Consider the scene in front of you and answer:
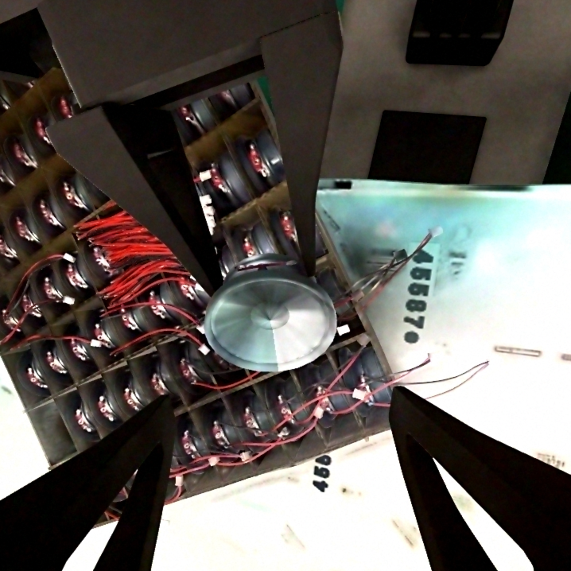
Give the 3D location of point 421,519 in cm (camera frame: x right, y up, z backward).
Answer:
(3.6, -6.3, -9.2)

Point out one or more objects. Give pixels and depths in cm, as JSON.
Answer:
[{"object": "loudspeaker", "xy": [223, 433], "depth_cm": 27.6}]

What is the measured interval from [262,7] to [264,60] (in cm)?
1.0

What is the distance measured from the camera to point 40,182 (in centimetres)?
32.1

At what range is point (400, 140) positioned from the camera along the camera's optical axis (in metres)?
0.801

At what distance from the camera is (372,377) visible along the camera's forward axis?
0.820ft

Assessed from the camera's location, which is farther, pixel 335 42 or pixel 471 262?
pixel 471 262

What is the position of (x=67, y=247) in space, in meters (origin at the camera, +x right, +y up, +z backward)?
(-0.202, 0.033, -0.322)

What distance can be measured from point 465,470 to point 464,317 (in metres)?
0.237

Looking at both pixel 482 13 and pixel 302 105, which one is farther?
pixel 482 13

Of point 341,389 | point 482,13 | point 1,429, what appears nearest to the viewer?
point 341,389

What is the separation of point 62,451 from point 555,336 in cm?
44.4

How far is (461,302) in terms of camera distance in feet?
0.938

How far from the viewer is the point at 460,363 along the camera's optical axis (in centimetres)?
28.6

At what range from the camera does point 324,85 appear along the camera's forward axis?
0.099 metres

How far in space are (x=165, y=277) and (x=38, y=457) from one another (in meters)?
0.310

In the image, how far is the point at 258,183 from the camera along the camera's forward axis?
27.3 cm

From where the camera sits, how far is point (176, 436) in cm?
28.4
